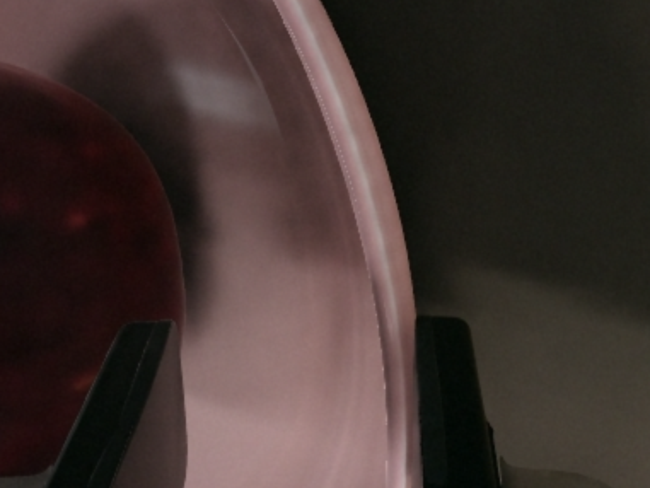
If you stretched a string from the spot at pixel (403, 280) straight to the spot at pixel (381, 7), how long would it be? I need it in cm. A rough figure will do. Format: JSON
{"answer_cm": 4}
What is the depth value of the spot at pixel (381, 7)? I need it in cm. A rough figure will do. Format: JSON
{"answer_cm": 12}
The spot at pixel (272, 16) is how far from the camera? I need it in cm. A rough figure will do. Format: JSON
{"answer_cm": 12}
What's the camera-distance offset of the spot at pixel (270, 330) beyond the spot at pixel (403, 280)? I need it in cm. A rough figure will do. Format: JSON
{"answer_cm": 5}
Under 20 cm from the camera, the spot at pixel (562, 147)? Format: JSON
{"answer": true}
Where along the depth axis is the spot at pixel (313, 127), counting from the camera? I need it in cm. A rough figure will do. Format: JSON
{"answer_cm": 12}
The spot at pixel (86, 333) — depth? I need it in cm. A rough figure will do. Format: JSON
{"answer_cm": 12}
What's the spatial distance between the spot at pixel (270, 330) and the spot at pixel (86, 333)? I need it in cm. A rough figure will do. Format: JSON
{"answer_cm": 4}
